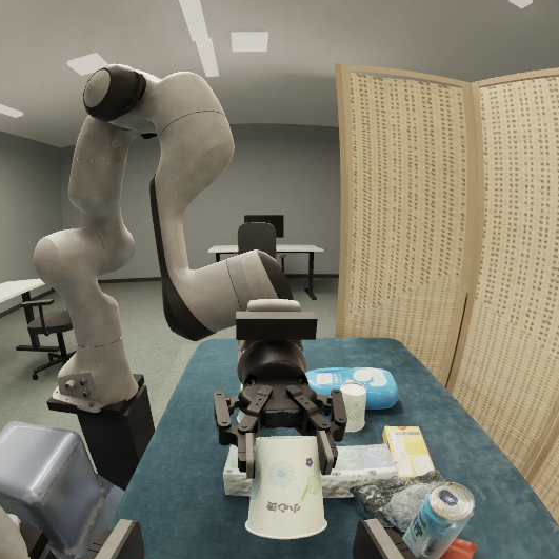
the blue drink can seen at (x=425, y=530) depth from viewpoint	22 cm
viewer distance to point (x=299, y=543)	31 cm
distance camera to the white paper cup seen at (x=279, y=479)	21 cm
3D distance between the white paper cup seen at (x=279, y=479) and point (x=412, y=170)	104 cm
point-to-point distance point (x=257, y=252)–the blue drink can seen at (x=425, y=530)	40 cm
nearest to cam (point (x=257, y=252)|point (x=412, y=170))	point (x=257, y=252)
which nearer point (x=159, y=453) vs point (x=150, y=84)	point (x=150, y=84)
